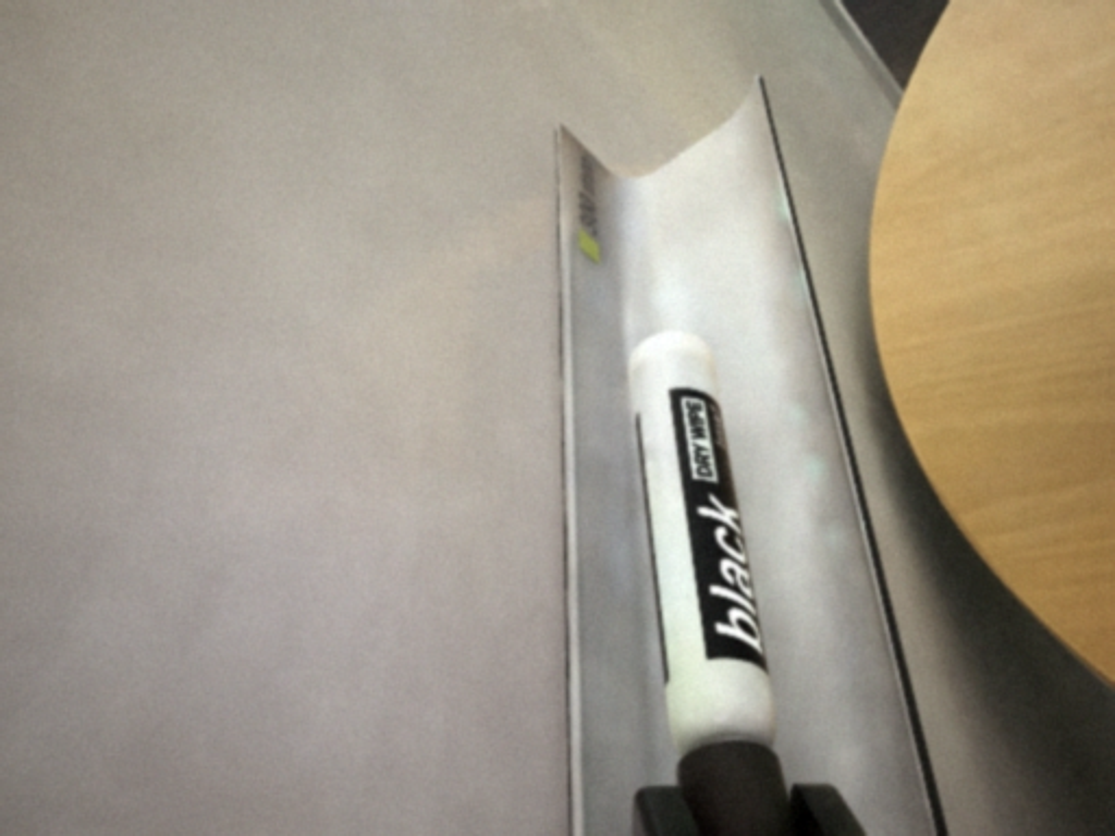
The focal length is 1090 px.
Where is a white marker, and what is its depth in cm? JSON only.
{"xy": [724, 652], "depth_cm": 17.1}
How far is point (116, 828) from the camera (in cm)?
13.2
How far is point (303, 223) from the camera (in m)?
0.21
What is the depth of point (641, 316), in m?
0.31
